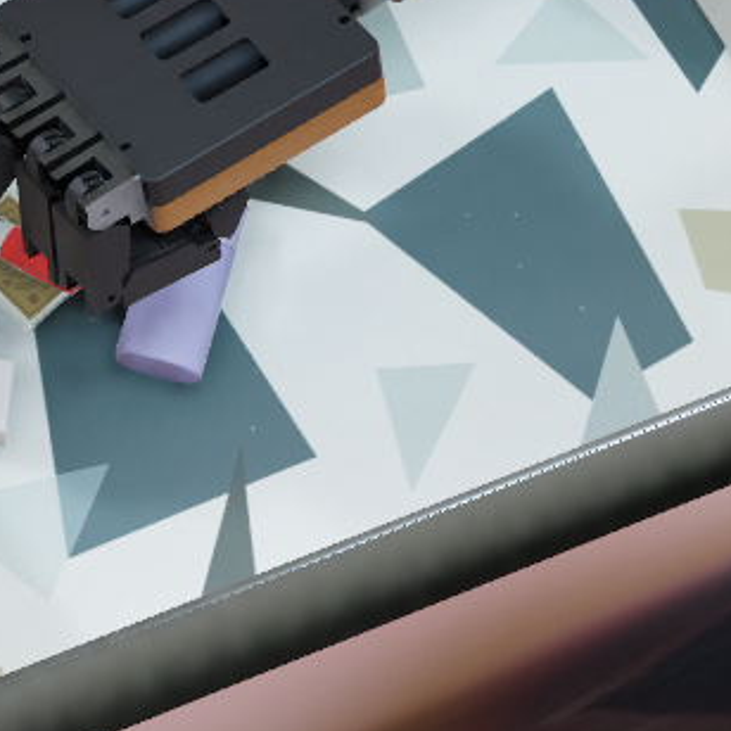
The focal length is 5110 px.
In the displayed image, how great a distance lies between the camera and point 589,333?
7.572 ft

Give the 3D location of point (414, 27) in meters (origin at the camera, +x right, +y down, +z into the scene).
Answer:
(0.022, -0.156, 2.351)

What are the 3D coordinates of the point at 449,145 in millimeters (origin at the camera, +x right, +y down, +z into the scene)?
(38, -100, 2333)

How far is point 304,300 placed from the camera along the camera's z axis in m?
2.300

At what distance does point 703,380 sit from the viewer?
90.79 inches

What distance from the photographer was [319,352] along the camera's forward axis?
229.2cm

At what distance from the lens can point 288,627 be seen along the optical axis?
938mm

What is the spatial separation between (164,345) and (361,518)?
116 mm

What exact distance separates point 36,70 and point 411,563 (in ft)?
3.955

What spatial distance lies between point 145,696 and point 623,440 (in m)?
0.103

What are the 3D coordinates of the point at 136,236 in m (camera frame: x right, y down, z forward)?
(-0.096, -0.054, 2.139)

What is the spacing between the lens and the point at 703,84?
7.730ft

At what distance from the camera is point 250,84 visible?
2.115 m

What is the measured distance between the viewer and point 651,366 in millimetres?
2306

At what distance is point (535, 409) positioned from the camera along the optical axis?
90.28 inches
